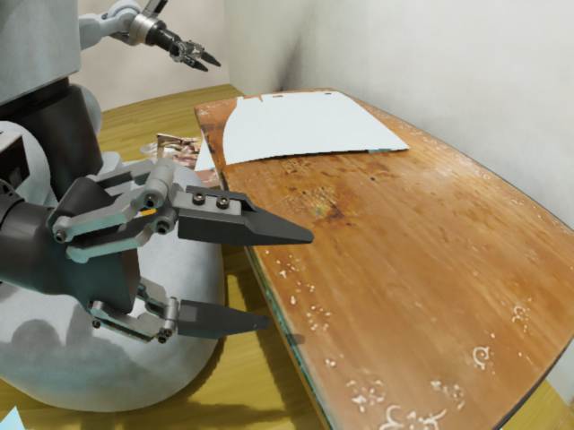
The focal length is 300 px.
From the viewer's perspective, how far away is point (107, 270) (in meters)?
0.122

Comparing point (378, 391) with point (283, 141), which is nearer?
point (378, 391)

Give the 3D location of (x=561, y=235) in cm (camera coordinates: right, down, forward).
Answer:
(37.5, 2.8, 28.1)

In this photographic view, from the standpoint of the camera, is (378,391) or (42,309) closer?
(378,391)

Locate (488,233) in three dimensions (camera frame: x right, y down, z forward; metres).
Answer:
(0.238, 0.022, 0.294)

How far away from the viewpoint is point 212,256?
462mm

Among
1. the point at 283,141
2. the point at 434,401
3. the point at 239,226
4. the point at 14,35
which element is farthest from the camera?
the point at 283,141

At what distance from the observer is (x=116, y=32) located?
1.825 feet

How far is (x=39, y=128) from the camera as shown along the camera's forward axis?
28.0cm

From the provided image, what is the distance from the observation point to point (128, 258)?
131 millimetres

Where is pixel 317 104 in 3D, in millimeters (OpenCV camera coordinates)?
(71, -263, 668)

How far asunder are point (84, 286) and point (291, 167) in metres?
0.333

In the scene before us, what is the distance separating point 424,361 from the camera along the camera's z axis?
18.4 cm

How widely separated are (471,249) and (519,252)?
69mm

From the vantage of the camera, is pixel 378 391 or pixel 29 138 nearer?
pixel 378 391

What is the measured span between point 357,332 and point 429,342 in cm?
5.8

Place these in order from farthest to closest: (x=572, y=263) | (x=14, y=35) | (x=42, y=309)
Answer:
(x=42, y=309)
(x=572, y=263)
(x=14, y=35)

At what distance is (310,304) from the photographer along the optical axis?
0.771ft

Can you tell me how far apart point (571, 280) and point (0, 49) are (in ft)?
2.347

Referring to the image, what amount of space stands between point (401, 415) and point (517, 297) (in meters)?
0.168

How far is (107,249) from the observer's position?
105 mm

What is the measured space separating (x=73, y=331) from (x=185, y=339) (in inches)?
5.98

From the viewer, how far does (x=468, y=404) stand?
0.150 m
